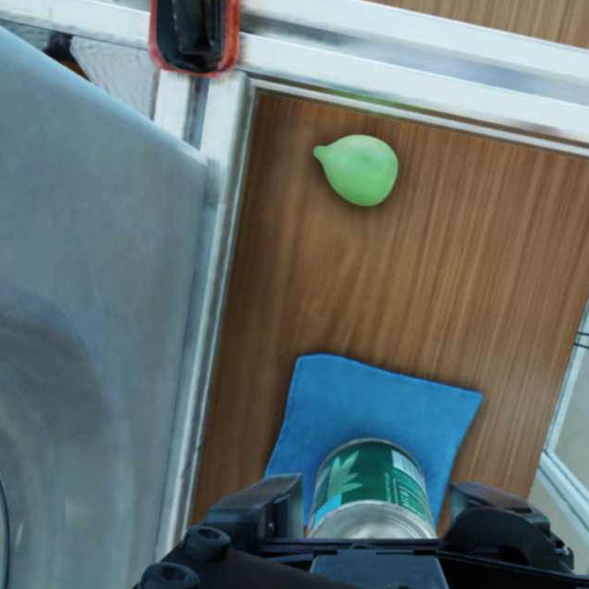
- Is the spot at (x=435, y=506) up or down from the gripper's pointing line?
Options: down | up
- down
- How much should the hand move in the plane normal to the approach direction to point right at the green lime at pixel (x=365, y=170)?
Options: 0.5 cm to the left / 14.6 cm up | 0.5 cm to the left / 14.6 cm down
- 0.5 cm to the left / 14.6 cm up
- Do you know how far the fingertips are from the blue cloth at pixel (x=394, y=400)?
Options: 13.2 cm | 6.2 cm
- 13.2 cm
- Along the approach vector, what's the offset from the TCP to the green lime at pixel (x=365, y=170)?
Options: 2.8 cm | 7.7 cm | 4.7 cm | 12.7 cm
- 7.7 cm
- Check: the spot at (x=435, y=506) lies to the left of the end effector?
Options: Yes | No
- No
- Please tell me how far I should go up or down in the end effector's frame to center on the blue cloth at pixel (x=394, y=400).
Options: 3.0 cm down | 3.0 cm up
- 3.0 cm up
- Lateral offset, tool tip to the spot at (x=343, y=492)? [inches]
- 0.6 in to the left
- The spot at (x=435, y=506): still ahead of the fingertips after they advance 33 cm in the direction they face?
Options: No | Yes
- No
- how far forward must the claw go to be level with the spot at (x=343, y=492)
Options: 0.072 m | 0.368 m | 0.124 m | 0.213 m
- 0.072 m
